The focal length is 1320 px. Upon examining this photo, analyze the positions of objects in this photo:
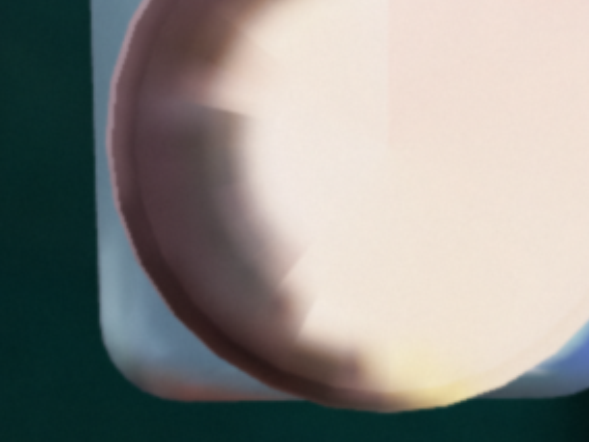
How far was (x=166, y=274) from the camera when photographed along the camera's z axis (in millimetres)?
96

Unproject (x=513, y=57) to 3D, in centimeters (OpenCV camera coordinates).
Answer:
(1.6, -1.2, 9.4)

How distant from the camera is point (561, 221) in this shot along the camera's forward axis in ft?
0.312

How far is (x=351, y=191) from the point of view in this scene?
3.74 inches

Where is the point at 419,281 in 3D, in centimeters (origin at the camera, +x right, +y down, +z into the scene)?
(0.9, 0.4, 9.6)

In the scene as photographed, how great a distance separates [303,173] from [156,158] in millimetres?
11

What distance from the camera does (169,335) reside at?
0.414 feet

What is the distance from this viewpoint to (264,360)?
0.316ft

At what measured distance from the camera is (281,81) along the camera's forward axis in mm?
94

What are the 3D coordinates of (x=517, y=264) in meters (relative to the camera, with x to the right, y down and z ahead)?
(0.016, 0.003, 0.095)

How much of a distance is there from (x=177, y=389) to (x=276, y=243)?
0.038 meters

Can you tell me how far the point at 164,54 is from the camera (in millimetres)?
94

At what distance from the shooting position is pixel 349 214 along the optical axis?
0.312 ft

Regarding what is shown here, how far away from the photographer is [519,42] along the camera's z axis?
94 mm
